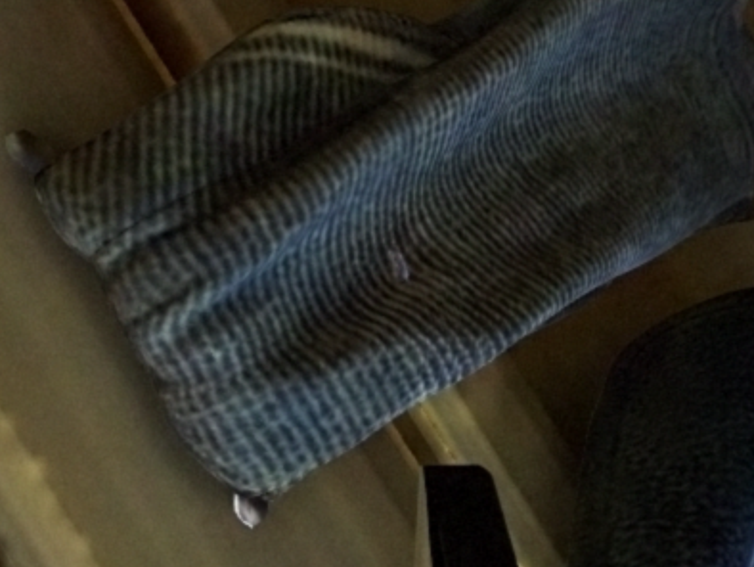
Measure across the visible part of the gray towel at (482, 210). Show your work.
True size ≈ 11.6 cm
Endpoints: (365, 7), (549, 324)
Size in the image = sqrt((549 - 365)^2 + (324 - 7)^2) = 367 px
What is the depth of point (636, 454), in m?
0.490
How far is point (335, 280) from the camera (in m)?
0.417
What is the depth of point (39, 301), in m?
0.398
